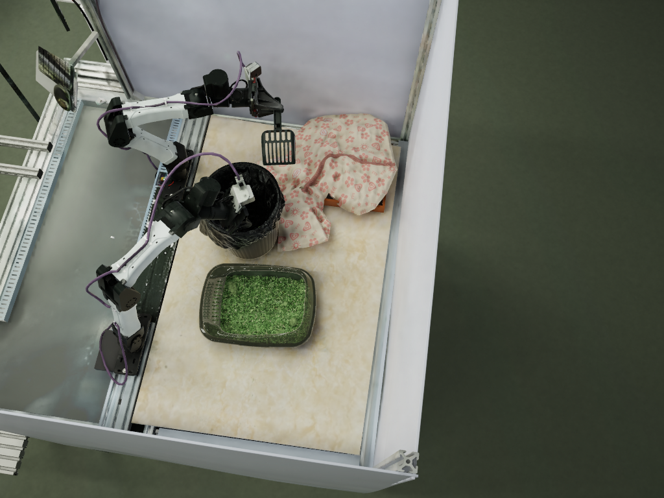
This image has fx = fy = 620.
<question>Tell me the distance from the viewpoint to the litter box at [224, 270].
Options: 1.98 metres | 1.10 metres | 0.61 metres | 3.57 metres</question>
<answer>1.98 metres</answer>
<question>Tell me the distance from the viewpoint to the slotted litter scoop at [279, 121].
Options: 1.11 metres | 5.03 metres | 1.84 metres | 3.04 metres</question>
<answer>1.84 metres</answer>
<question>Tell me the distance from the viewpoint to pixel [427, 110].
Options: 1.62 metres | 1.13 metres</question>
<answer>1.62 metres</answer>
<question>Tell me the distance from the viewpoint to pixel [192, 235].
Options: 1.18 metres | 2.11 metres | 3.79 metres | 0.66 metres</question>
<answer>2.11 metres</answer>
<question>Tell me the distance from the viewpoint to pixel [4, 237].
Options: 4.45 metres | 2.10 metres</question>
<answer>2.10 metres</answer>
<question>Tell me the distance from the viewpoint to pixel [411, 157].
Options: 2.00 metres | 4.13 metres | 0.97 metres</question>
<answer>2.00 metres</answer>
